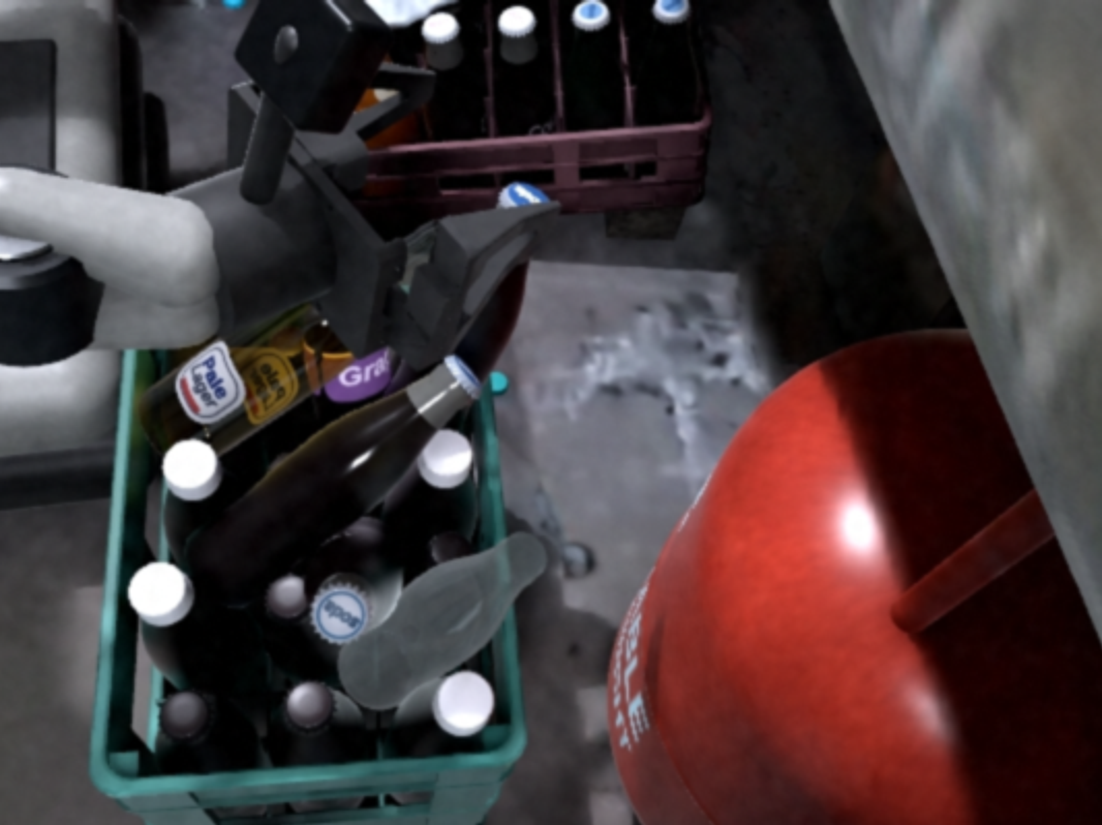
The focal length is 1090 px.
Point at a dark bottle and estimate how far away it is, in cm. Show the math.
Location: (304, 509)
Endpoints: (200, 585), (456, 381)
Apparent span = sqrt((456 - 200)^2 + (585 - 381)^2) = 327 px
Actual span: about 18.8 cm
Distance = focal length * actual span / apparent span = 1090 * 18.8 / 327 = 62.7 cm
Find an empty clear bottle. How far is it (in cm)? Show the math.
Location: (435, 639)
Endpoints: (417, 578), (470, 657)
Apparent span = sqrt((470 - 417)^2 + (657 - 578)^2) = 95 px
Actual span: about 5.3 cm
Distance = focal length * actual span / apparent span = 1090 * 5.3 / 95 = 60.8 cm
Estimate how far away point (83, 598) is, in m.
0.86
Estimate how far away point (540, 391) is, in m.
0.99
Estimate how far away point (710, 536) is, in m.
0.55
